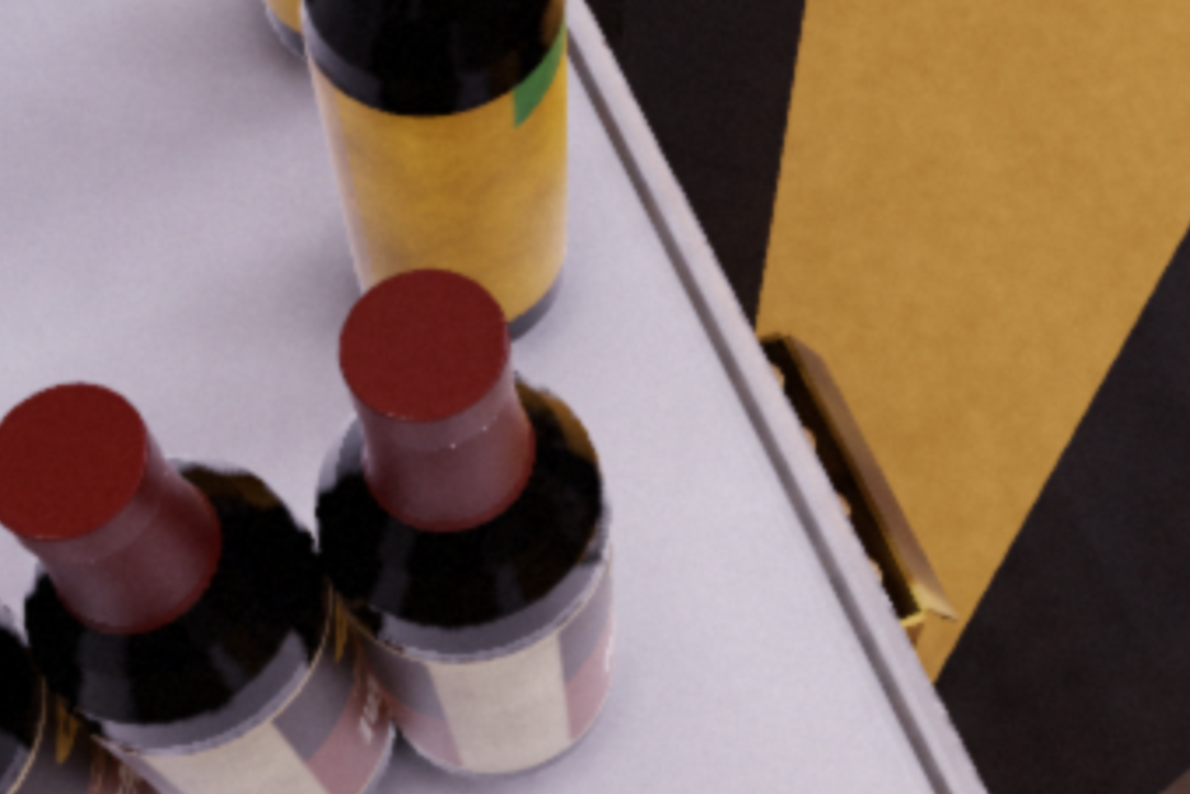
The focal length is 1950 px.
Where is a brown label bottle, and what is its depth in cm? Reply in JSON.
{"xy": [488, 673], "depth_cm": 46.4}
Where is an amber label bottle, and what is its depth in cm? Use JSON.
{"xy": [383, 54], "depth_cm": 48.1}
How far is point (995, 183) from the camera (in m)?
1.947
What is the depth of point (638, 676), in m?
0.594
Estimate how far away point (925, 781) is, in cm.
58.1
